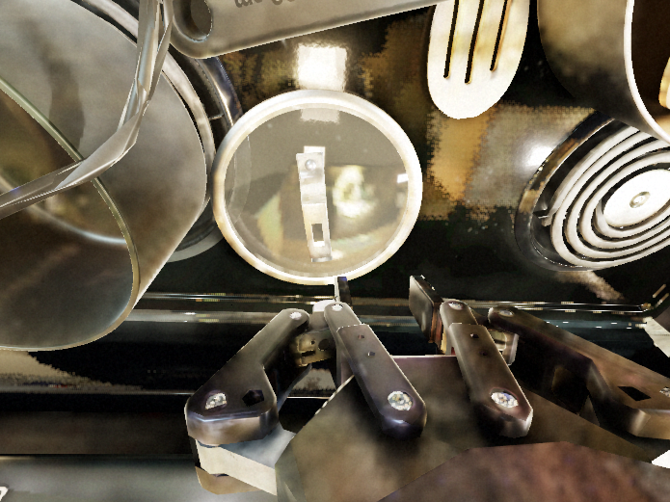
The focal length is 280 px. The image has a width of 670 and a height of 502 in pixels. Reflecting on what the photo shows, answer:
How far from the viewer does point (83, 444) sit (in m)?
0.238

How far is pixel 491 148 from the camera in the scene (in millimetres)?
224

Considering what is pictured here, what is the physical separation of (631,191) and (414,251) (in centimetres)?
17.9

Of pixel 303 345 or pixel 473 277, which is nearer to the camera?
pixel 303 345

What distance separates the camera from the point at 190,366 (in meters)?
0.272

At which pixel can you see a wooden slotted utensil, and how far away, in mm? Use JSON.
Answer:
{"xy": [470, 99], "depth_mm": 193}

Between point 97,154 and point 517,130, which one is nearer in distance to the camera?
point 97,154

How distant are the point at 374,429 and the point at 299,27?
150 millimetres

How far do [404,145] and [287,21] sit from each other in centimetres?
11.7

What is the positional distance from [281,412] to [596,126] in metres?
0.361

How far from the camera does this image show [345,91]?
7.66 inches

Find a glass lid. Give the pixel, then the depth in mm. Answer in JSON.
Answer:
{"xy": [350, 182], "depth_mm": 214}

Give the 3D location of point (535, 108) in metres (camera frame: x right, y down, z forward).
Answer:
(0.147, -0.105, 0.208)

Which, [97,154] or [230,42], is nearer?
[97,154]

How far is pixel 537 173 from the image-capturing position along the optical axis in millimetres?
236

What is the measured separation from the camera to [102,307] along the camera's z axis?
17.8cm

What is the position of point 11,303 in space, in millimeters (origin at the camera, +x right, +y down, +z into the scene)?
(-213, 34, 173)

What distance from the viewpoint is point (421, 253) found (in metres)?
0.283

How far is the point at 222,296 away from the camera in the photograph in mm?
303
